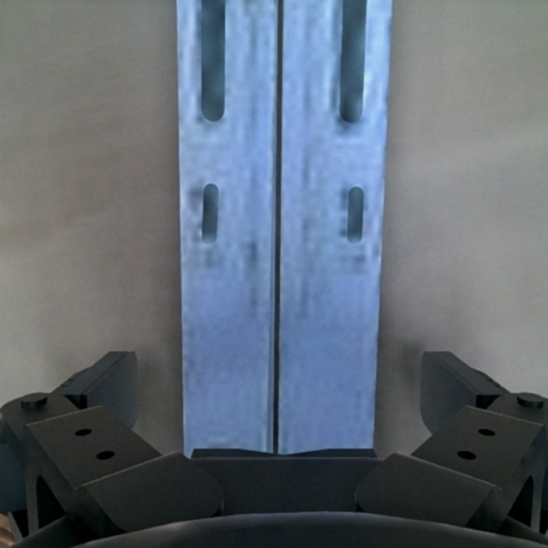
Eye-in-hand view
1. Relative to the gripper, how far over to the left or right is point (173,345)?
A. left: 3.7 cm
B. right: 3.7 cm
A
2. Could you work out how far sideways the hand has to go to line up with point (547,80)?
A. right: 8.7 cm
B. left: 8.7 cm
A
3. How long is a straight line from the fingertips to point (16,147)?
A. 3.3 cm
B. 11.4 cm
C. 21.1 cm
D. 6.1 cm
B
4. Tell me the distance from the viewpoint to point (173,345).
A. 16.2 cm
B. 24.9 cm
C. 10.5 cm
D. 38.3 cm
A
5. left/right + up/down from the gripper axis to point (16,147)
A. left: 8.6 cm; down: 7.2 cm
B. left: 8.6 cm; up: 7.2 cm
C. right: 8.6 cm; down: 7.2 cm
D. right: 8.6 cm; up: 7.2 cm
B
